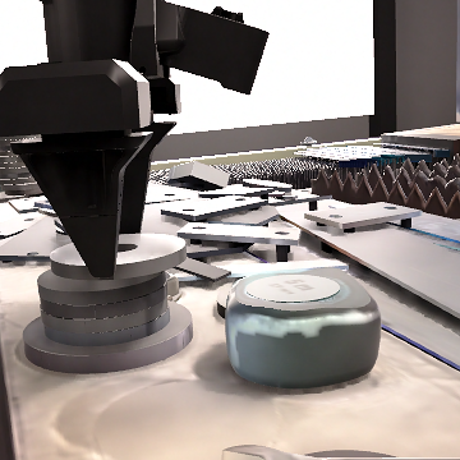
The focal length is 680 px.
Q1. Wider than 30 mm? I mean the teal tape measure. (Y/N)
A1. Y

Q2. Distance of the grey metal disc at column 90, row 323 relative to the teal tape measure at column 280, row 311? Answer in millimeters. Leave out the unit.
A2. 107

